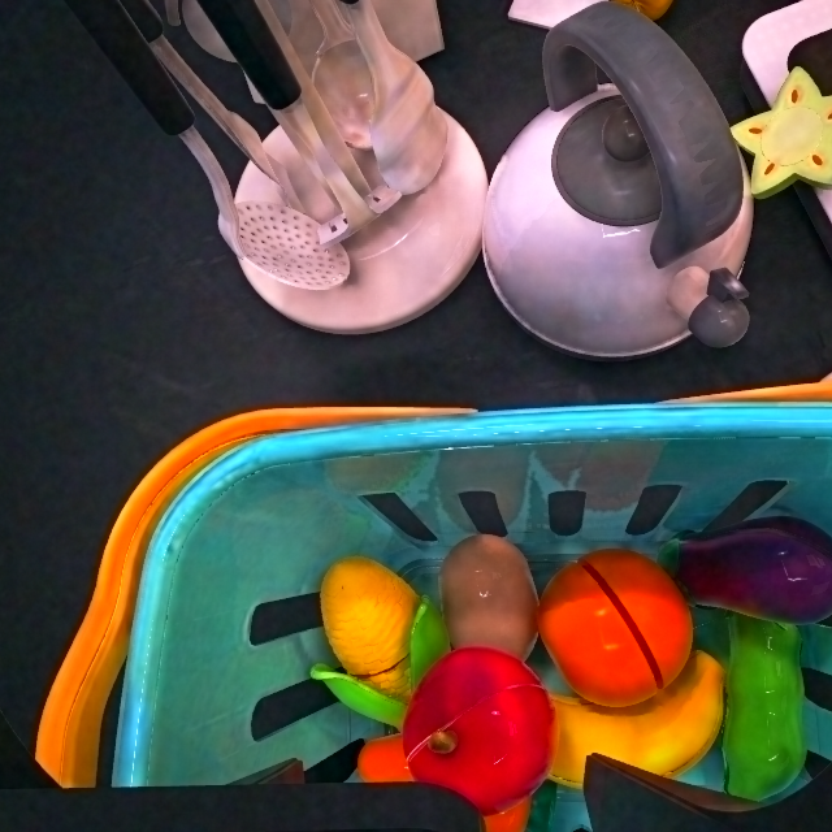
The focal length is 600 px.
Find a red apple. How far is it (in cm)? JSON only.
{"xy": [515, 720], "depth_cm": 19.2}
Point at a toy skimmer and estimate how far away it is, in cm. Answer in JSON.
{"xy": [295, 255], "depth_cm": 28.2}
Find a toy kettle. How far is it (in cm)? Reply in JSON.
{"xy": [566, 307], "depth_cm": 25.3}
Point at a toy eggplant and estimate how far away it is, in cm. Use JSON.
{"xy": [801, 581], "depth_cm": 19.3}
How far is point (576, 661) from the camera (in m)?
0.21
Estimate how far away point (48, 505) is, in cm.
31.3
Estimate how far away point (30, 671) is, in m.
0.30
